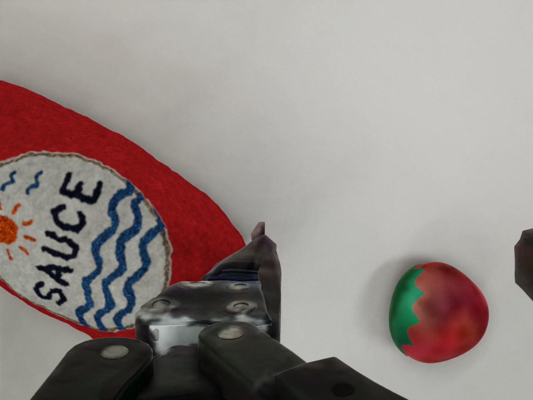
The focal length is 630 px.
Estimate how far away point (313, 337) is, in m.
0.318
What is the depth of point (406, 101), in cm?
28.9
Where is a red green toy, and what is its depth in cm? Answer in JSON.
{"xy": [453, 318], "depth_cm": 27.3}
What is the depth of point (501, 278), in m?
0.310
